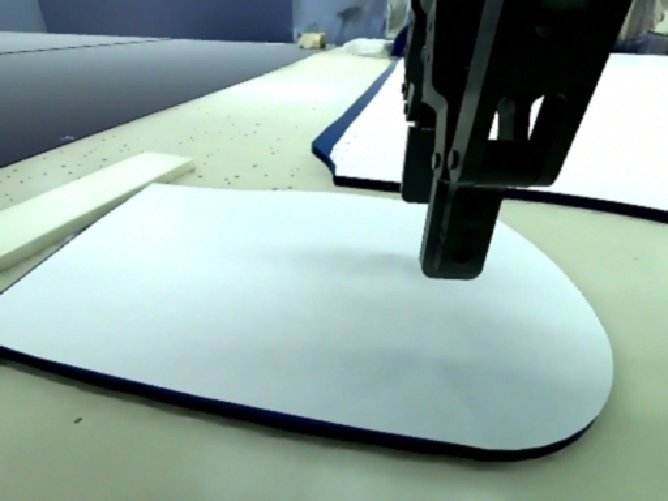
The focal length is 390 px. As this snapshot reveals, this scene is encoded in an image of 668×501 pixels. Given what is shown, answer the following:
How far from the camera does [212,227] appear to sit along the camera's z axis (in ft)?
0.788

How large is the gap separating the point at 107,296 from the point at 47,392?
1.90 inches

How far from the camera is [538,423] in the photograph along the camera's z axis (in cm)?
13.0

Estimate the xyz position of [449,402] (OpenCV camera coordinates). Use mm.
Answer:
(40, 53, 136)

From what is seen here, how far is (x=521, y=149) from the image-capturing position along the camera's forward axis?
9.5cm

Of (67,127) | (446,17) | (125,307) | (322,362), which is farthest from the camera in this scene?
(67,127)

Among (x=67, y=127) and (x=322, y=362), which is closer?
(x=322, y=362)

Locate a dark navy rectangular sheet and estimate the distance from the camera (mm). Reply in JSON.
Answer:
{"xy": [91, 89], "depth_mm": 647}

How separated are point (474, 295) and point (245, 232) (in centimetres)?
13.5

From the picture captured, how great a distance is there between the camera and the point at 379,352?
15.5 centimetres

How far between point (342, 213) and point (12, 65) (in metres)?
1.022

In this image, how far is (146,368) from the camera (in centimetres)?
14.6

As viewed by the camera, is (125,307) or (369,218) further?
(369,218)

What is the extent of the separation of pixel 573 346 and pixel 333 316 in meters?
0.101

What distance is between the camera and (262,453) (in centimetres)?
12.6

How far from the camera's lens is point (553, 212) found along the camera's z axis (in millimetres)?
286

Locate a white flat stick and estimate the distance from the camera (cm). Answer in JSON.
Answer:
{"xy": [69, 206], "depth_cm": 25.3}

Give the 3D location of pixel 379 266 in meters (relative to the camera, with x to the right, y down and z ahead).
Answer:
(0.024, 0.009, 0.207)

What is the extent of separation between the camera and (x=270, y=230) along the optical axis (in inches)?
9.40
